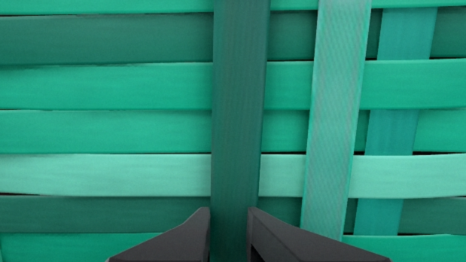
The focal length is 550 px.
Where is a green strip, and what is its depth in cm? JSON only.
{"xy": [347, 29], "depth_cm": 16.4}
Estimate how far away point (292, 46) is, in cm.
17.1
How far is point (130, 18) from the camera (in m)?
0.170
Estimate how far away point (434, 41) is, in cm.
16.9
